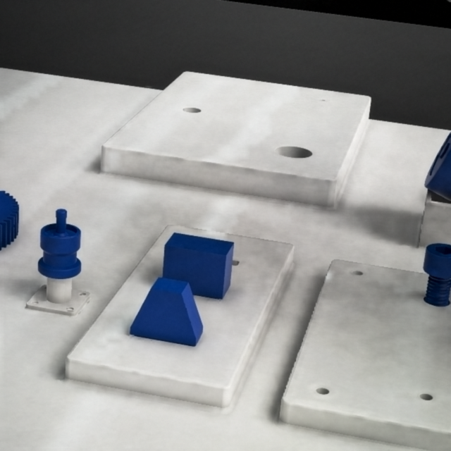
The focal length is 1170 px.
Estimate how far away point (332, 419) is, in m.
0.329
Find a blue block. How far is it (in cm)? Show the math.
Pixel: (177, 309)
Opposite edges: (164, 341), (175, 279)
Size in the image = √((175 − 164)² + (341 − 279)²) = 63 px
True size ≈ 1.9 cm
Distance from the camera = focal length × true size / size in the image = 1170 × 1.9 / 63 = 35.3 cm
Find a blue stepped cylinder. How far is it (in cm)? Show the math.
Pixel: (60, 238)
Opposite edges: (59, 209), (59, 278)
Size in the image = 278 − 209 = 69 px
True size ≈ 2.3 cm
Distance from the camera = focal length × true size / size in the image = 1170 × 2.3 / 69 = 39.0 cm
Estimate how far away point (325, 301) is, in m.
0.395
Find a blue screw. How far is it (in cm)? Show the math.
Pixel: (440, 258)
Opposite edges: (436, 243), (436, 306)
Size in the image = 306 − 243 = 63 px
True size ≈ 2.2 cm
Distance from the camera = focal length × true size / size in the image = 1170 × 2.2 / 63 = 40.9 cm
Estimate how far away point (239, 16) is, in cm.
90.7
